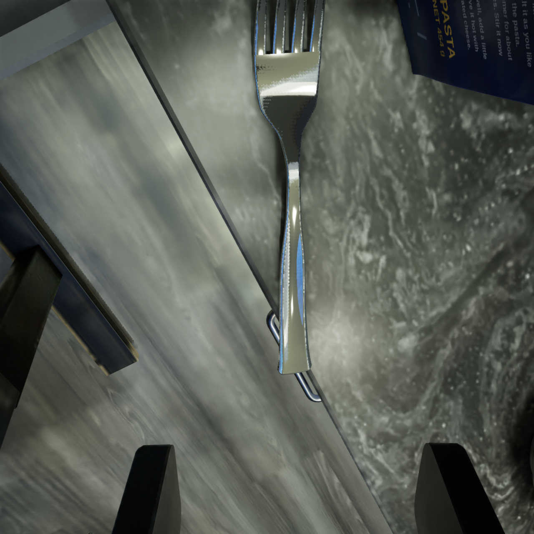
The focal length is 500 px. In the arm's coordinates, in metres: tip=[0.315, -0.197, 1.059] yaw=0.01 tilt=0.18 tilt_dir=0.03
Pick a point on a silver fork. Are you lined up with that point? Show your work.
Silver fork: pixel (277, 100)
Going straight down, the gripper lands at: (177, 65)
Gap right in the image ≈ 0.021 m
Gap up in the image ≈ 0.053 m, after correcting for the viewing angle (in raw pixels, the point is below the landing spot)
Image right, in the arm's axes = (cos(yaw), sin(yaw)) = (cos(0.01), sin(0.01)) = (1.000, 0.010)
Image up, in the arm's axes = (-sin(yaw), cos(yaw)) = (-0.010, 1.000)
Move = gap right * image right + gap up * image up = 0.021 * (1.000, 0.010) + 0.053 * (-0.010, 1.000) = (0.020, 0.053) m
Goal = tip + move = (0.315, -0.197) + (0.020, 0.053) = (0.335, -0.144) m
Length of the move = sqrt(0.020^2 + 0.053^2) = 0.057 m
Lined up (within 0.02 m)? 0.057 >= 0.02, so no
